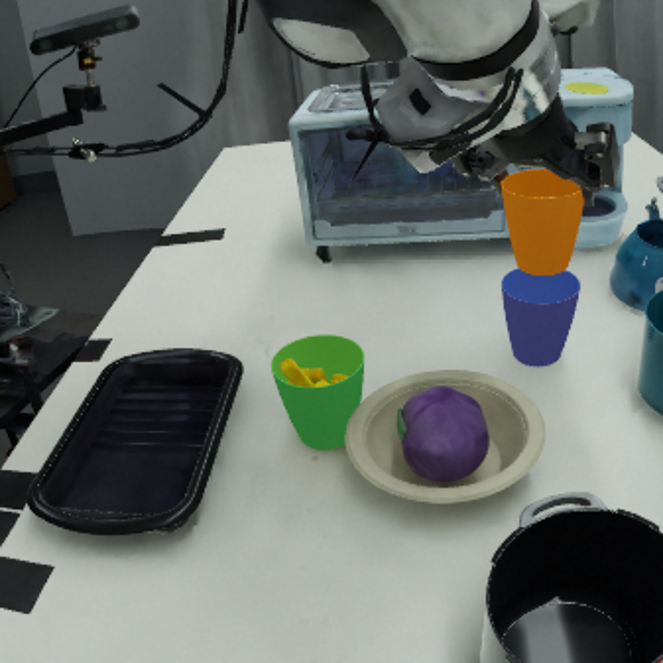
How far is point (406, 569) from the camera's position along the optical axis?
1.436ft

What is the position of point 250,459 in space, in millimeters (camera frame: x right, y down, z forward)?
(-69, 113, 554)

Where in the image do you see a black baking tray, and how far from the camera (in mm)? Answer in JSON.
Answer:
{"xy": [144, 416], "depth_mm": 612}

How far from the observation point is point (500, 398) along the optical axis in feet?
1.755

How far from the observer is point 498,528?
45.8cm

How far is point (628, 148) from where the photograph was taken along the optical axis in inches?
44.59

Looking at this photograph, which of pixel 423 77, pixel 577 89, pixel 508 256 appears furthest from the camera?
pixel 508 256

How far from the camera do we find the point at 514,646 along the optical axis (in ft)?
1.212

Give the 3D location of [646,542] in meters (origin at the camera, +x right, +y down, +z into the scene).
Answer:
(0.185, 0.129, 0.337)

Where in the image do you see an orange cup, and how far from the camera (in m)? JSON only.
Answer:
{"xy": [547, 215], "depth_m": 0.516}

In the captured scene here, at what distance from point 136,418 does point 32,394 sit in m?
0.188

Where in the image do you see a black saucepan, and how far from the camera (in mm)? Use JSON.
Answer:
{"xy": [618, 622], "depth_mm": 366}

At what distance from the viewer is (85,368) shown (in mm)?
697

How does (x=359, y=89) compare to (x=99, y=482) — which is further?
(x=359, y=89)

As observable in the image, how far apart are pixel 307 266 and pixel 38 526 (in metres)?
0.502

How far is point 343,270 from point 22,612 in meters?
0.576

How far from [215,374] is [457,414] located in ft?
0.899

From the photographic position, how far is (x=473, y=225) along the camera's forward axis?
79.5 centimetres

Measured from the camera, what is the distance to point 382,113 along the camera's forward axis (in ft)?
1.371

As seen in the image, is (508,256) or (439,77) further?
(508,256)
